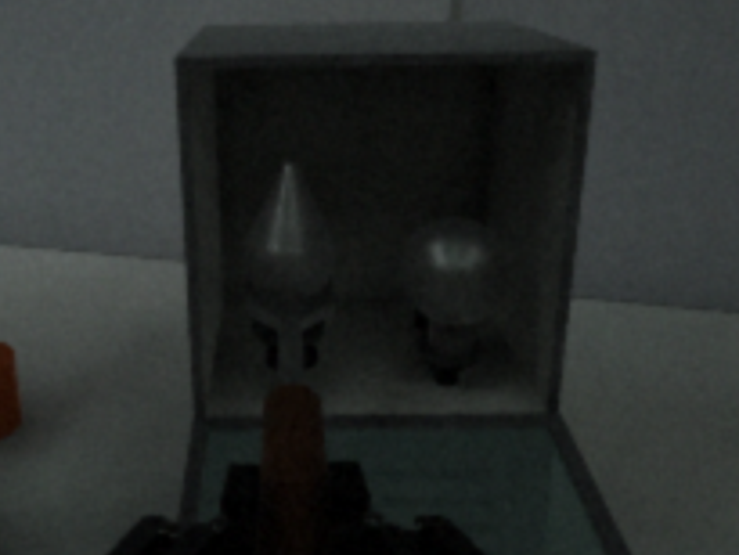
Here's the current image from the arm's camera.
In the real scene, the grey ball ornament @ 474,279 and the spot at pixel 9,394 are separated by 266 mm, point to point.
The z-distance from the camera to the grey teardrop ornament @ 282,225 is 268 mm.
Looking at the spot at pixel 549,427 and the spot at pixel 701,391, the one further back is the spot at pixel 701,391.
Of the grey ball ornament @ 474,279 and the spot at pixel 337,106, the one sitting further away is the spot at pixel 337,106.
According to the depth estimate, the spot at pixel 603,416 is 466 mm from the camera.
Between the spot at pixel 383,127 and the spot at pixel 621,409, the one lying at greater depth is the spot at pixel 621,409.
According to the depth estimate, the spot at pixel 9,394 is 413 mm from the camera.
